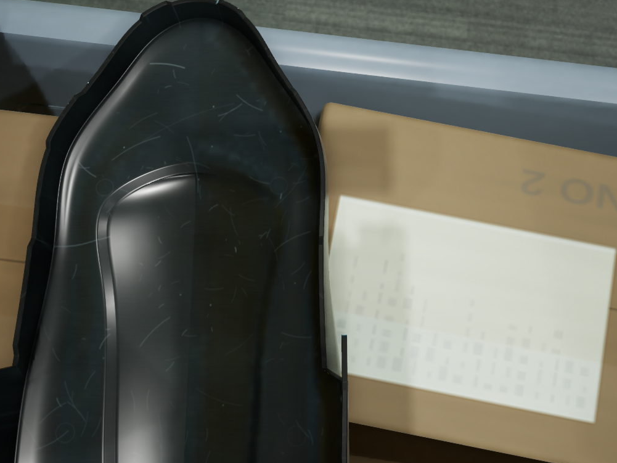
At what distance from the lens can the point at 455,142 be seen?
27.1 centimetres

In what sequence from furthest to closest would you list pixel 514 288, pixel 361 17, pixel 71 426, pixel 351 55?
pixel 361 17
pixel 351 55
pixel 514 288
pixel 71 426

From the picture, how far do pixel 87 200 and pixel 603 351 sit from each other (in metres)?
0.244

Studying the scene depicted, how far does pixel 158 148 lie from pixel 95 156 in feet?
0.096

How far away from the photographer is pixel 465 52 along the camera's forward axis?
29.3cm

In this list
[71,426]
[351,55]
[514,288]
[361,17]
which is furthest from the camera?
[361,17]

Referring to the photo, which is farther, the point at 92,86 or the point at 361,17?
the point at 361,17

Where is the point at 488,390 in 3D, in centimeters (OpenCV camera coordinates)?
(8.1, 7.2, 25.6)

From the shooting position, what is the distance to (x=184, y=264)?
260 millimetres

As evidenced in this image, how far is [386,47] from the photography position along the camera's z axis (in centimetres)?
29.1

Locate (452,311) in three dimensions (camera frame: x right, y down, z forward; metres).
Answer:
(0.066, 0.037, 0.261)

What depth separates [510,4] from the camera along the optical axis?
848mm

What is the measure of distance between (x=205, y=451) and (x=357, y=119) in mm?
165

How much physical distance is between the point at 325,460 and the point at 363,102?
18.7cm

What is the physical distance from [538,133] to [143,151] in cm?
21.9

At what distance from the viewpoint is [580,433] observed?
0.835 feet

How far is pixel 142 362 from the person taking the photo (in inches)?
9.85

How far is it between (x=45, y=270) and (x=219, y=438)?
10.4cm

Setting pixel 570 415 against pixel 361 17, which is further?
pixel 361 17

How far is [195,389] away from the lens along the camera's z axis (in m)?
0.249

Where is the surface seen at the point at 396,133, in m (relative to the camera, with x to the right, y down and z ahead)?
(0.042, -0.047, 0.271)

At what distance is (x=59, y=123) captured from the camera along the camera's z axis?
24.6cm
